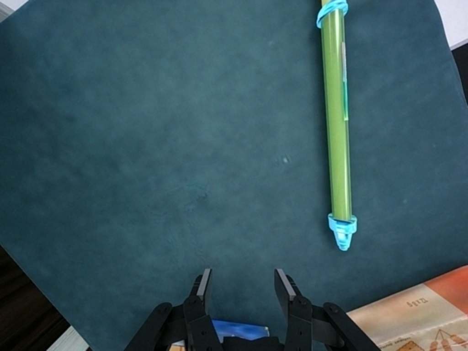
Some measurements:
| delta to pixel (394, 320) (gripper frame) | Right 22 cm, down 10 cm and forward 7 cm |
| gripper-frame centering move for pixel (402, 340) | Right 22 cm and down 12 cm |
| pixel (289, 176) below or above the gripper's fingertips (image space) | Above |
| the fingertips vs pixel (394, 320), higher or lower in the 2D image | Higher |
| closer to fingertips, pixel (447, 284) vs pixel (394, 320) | Pixel (394, 320) |
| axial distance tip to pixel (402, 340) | 6 cm |
